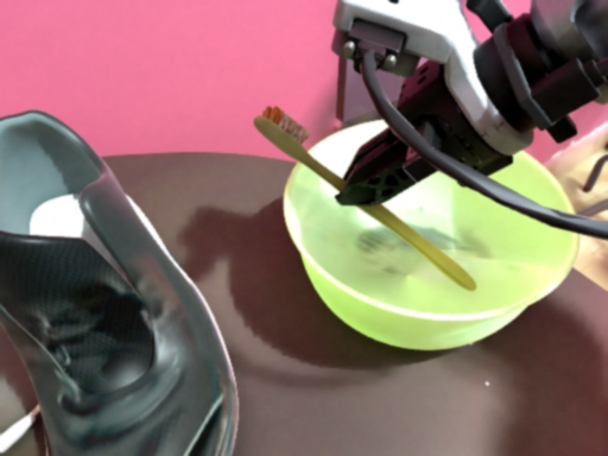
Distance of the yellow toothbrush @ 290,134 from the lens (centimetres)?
Maybe 28.3 cm.

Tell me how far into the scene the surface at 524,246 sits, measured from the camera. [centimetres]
It's roughly 33.5 cm from the lens.

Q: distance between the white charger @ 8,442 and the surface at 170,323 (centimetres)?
That's roughly 12.4 cm.

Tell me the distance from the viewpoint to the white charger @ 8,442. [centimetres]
Roughly 27.3 cm.

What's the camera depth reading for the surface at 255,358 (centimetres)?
About 31.9 cm.

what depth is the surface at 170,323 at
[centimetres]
It's about 26.3 cm away.

